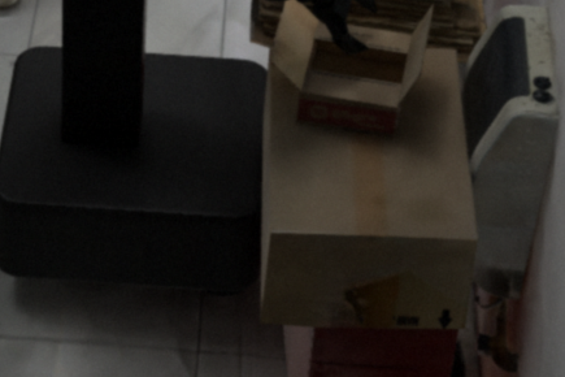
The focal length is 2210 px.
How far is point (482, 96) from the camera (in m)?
4.46
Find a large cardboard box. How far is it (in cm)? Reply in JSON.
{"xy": [409, 254], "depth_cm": 424.4}
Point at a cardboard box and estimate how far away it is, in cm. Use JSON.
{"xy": [369, 98], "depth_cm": 442.6}
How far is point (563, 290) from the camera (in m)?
4.07
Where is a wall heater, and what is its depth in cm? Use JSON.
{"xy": [487, 96], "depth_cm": 442.8}
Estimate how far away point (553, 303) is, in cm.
415.3
